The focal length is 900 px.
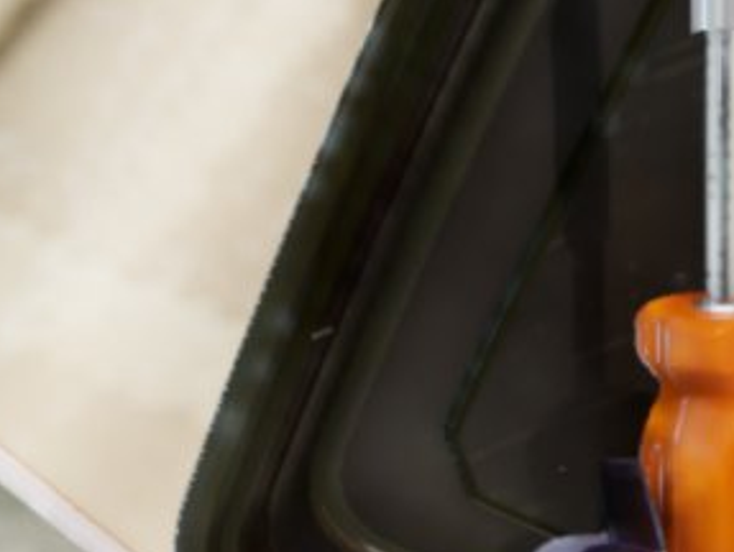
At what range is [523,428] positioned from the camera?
20.5 centimetres

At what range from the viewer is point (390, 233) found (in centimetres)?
18.7

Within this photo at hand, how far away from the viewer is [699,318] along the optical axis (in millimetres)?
136

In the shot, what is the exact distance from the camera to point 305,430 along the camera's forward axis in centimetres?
19.5

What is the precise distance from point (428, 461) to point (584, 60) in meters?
0.098

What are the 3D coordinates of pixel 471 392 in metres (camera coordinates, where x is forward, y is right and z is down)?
(0.206, 0.024, 0.027)

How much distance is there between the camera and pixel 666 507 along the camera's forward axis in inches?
5.69

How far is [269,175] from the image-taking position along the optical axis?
0.686 ft

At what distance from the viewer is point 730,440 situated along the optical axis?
0.135m

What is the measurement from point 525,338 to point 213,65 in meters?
0.089

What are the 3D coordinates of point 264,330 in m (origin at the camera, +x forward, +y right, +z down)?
(0.170, -0.018, 0.010)

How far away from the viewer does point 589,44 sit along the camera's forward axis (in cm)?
19.1

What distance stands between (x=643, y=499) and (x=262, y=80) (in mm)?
122

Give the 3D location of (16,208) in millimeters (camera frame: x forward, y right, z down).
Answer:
(220, -75, -14)

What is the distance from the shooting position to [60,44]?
0.695ft
